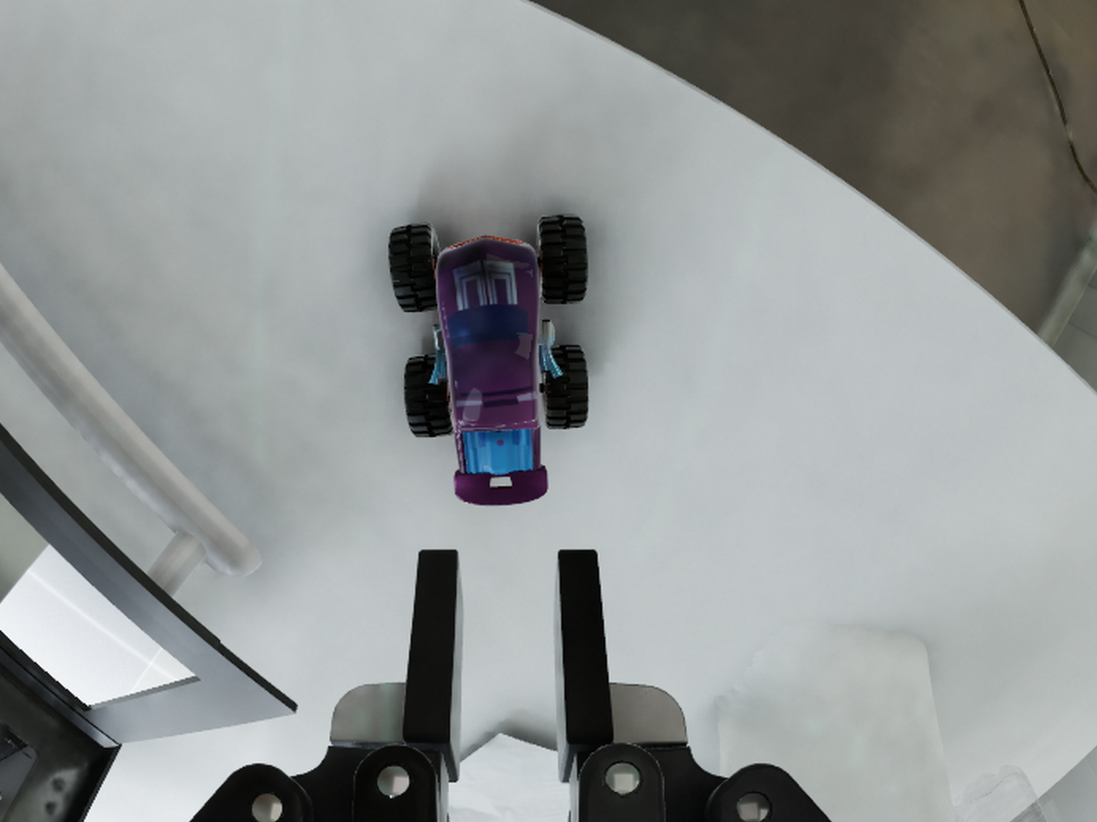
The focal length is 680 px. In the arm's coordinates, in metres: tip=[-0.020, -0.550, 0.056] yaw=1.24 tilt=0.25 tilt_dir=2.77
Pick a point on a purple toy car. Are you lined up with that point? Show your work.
Purple toy car: pixel (482, 414)
Spot straight below the gripper: (506, 434)
Offset right in the picture ~ -0.006 m
Offset up in the picture ~ 0.008 m
Picture right, in the arm's axes = (cos(yaw), sin(yaw)) = (cos(1.24), sin(1.24)) = (0.325, 0.946)
Picture up, in the arm's axes = (-sin(yaw), cos(yaw)) = (-0.946, 0.325)
Move = offset right * picture right + offset up * picture up = -0.006 * (0.325, 0.946) + 0.008 * (-0.946, 0.325) = (-0.010, -0.003) m
Goal = tip + move = (-0.020, -0.550) + (-0.010, -0.003) = (-0.030, -0.553) m
Distance to move = sqrt((-0.010)**2 + (-0.003)**2) = 0.010 m
Lined up (within 0.02 m)? 0.010 < 0.02, so yes
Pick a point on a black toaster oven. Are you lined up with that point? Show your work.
Black toaster oven: pixel (122, 642)
Spot straight below the gripper: (506, 434)
Offset right in the picture ~ -0.139 m
Offset up in the picture ~ -0.085 m
Picture right, in the arm's axes = (cos(yaw), sin(yaw)) = (cos(1.24), sin(1.24)) = (0.325, 0.946)
Picture up, in the arm's axes = (-sin(yaw), cos(yaw)) = (-0.946, 0.325)
Move = offset right * picture right + offset up * picture up = -0.139 * (0.325, 0.946) + (-0.085) * (-0.946, 0.325) = (0.035, -0.159) m
Goal = tip + move = (-0.020, -0.550) + (0.035, -0.159) = (0.015, -0.709) m
Distance to move = sqrt(0.035**2 + (-0.159)**2) = 0.163 m
Lined up (within 0.02 m)? 0.163 >= 0.02, so no
